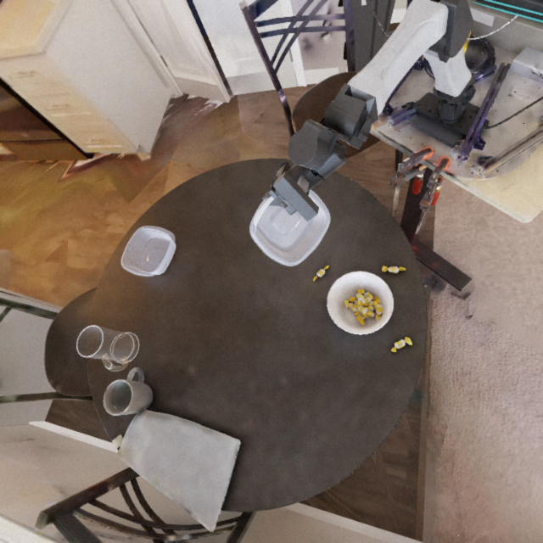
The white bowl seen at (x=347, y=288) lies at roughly 35 inches from the camera.
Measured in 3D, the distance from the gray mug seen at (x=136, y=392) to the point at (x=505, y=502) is 55 inches.
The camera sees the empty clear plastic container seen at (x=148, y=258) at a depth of 45 inches.
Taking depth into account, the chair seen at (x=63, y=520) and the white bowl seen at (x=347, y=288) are 36 inches apart.
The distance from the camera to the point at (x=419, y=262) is 64 inches.
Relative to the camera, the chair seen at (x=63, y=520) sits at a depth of 31 inches.
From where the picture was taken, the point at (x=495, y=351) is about 56 inches away.
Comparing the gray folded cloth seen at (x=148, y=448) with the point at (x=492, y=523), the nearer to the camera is the gray folded cloth seen at (x=148, y=448).
